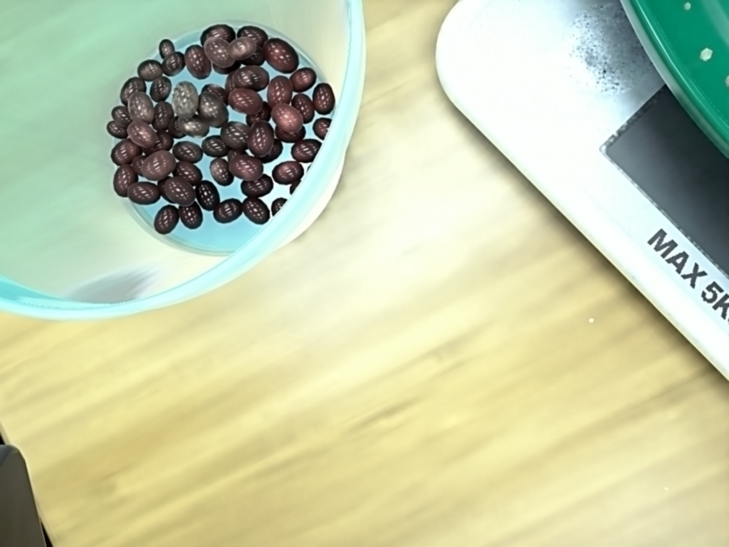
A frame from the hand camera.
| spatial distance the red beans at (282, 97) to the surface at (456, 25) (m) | 0.04 |
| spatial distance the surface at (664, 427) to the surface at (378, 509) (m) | 0.07 |
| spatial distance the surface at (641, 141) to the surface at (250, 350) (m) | 0.10 |
